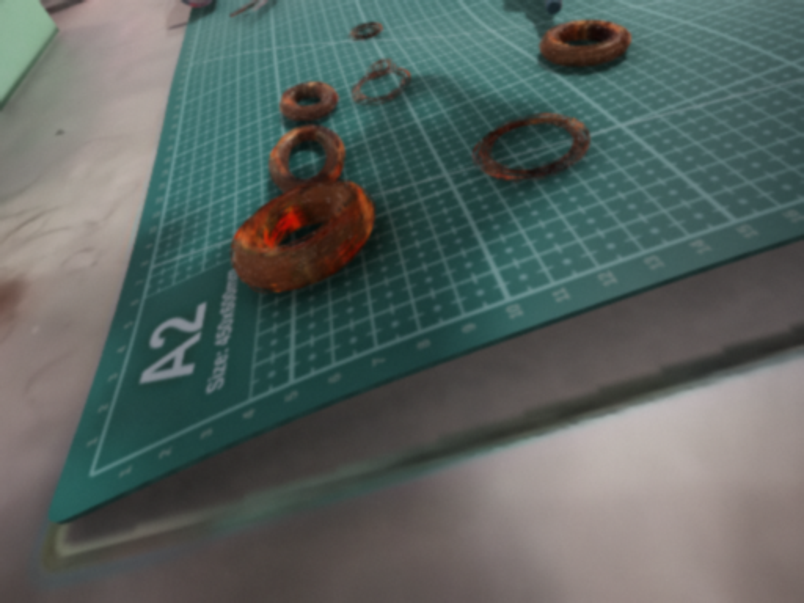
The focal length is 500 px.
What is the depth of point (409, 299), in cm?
12.1
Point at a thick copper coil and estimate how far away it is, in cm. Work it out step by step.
Location: (611, 41)
Edge pixels: (539, 43), (629, 43)
Size in the image = 629 - 539 = 90 px
Actual size ≈ 3.3 cm
Depth = focal length · actual size / size in the image = 500 · 3.3 / 90 = 18.3 cm
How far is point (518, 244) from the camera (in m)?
0.123
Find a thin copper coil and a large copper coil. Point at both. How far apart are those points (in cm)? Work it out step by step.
Thin copper coil: pixel (525, 171), depth ≈ 14.0 cm
Large copper coil: pixel (341, 234), depth ≈ 13.2 cm
Difference in the image plane ≈ 5.4 cm
Depth difference = 14.0 - 13.2 = 0.8 cm
Straight-line distance = √(difference in the image plane² + depth difference²) = √(5.4² + 0.8²) = 5.5 cm
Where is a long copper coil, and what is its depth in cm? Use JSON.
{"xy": [283, 182], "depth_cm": 17.3}
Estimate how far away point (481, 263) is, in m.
0.122
